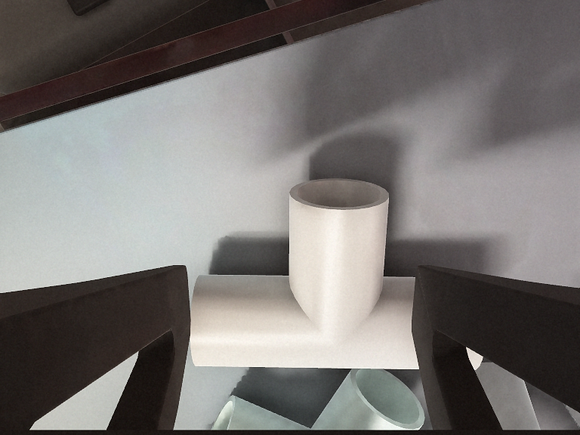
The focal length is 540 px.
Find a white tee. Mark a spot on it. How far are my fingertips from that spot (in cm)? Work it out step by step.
Where the fingertips would meet: at (301, 296), depth ≈ 10.5 cm
White tee: at (302, 313), depth ≈ 13.3 cm
Ahead = object depth - fingertip depth = 13.3 - 10.5 = 2.8 cm
Right of the fingertips ≈ 0.1 cm
Down from the fingertips ≈ 0.8 cm
Distance = √(ahead² + right² + down²) = √(2.8² + 0.1² + 0.8²) = 2.9 cm
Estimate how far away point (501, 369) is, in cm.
15.4
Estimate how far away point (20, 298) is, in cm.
5.4
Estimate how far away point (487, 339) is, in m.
0.069
